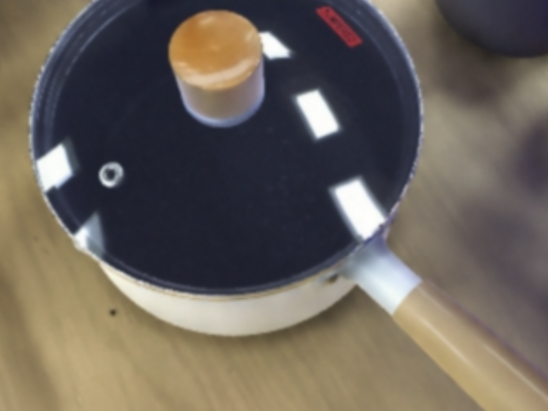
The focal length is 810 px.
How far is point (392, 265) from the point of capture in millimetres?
329

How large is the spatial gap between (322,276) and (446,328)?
53 mm

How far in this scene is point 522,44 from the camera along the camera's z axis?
43.8 cm

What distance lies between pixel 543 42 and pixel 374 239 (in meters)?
0.182

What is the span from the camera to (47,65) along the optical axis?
0.360m

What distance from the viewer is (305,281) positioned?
31.6 cm

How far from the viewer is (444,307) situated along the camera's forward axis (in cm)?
31.6

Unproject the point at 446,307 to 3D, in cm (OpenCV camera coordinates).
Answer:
(6.8, 4.0, 31.6)

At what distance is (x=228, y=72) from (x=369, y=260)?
3.79 inches

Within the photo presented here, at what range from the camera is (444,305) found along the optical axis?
31.7 cm

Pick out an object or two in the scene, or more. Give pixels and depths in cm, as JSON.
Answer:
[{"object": "dark grey cup", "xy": [545, 20], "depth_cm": 41.9}, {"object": "glass pot lid", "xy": [178, 101], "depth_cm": 33.3}]

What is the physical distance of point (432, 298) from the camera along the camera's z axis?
0.319 meters

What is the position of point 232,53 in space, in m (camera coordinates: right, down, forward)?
(-0.016, -0.058, 0.303)

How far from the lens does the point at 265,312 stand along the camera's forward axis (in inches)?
13.95
